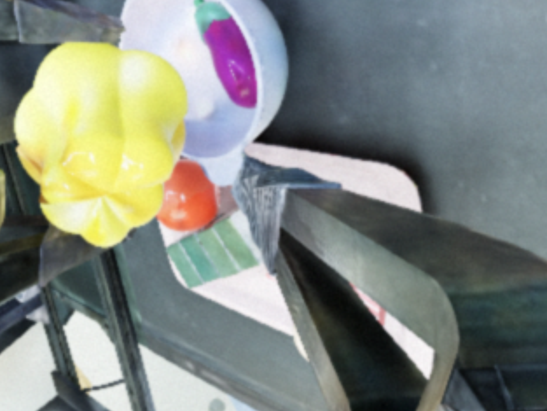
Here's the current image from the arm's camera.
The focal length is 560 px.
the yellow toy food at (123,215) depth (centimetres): 14
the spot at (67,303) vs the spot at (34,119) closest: spot at (34,119)
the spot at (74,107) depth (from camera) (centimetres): 13
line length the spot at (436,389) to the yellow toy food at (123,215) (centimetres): 8
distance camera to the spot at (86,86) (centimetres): 14
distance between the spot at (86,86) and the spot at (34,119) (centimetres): 2
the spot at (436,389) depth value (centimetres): 9
